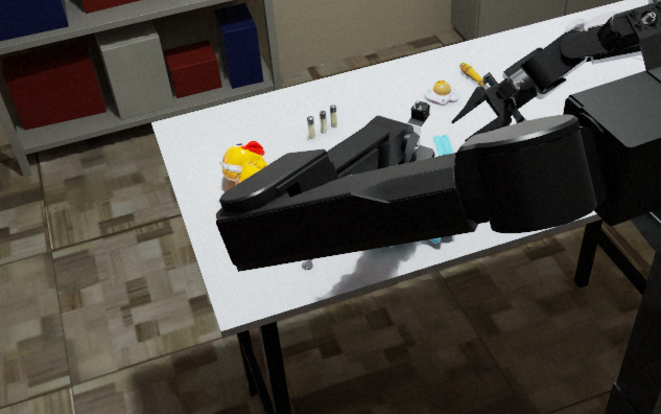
the spot at pixel (105,53) depth beyond the spot at pixel (167,352)	0.48 m
the spot at pixel (36,392) depth beyond the spot at pixel (258,192)	1.30 m
the spot at pixel (274,364) depth beyond the spot at pixel (575,144)	0.65 m
range to the spot at pixel (386,200)	0.97 m
distance from the spot at pixel (274,364) to the spot at pixel (386,200)	0.67 m
line length the spot at pixel (167,352) to the spot at pixel (105,53)	1.13 m
point-to-point distance the spot at pixel (36,392)–the spot at pixel (258,192)	1.60 m
